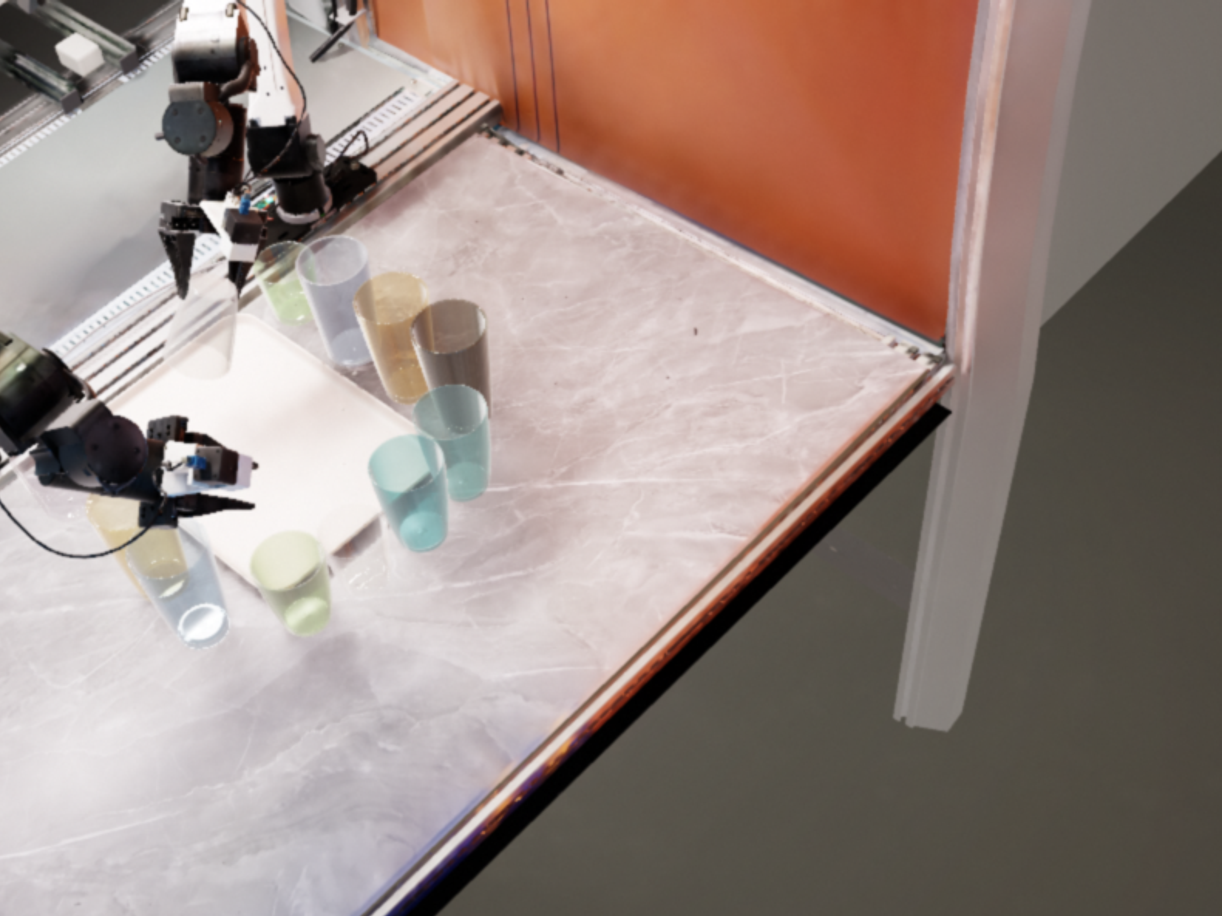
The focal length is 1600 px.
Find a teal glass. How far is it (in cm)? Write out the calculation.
Pixel: (402, 470)
Opposite edges: (397, 437), (434, 548)
Apparent span = √((434 − 397)² + (548 − 437)²) = 117 px
Physical span ≈ 12.5 cm
Depth = focal length × physical span / apparent span = 1600 × 12.5 / 117 = 170.9 cm
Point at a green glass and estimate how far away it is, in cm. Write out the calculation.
Pixel: (278, 564)
Opposite edges: (279, 531), (306, 636)
Apparent span = √((306 − 279)² + (636 − 531)²) = 108 px
Physical span ≈ 11.3 cm
Depth = focal length × physical span / apparent span = 1600 × 11.3 / 108 = 167.4 cm
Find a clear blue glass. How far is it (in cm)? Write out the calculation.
Pixel: (192, 569)
Opposite edges: (149, 599), (219, 575)
Apparent span = √((219 − 149)² + (599 − 575)²) = 74 px
Physical span ≈ 7.3 cm
Depth = focal length × physical span / apparent span = 1600 × 7.3 / 74 = 157.8 cm
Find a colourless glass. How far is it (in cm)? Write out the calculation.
Pixel: (198, 354)
Opposite edges: (191, 378), (221, 276)
Apparent span = √((221 − 191)² + (378 − 276)²) = 106 px
Physical span ≈ 11.6 cm
Depth = focal length × physical span / apparent span = 1600 × 11.6 / 106 = 175.1 cm
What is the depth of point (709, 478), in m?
1.71
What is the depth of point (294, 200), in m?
2.02
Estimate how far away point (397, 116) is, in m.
2.17
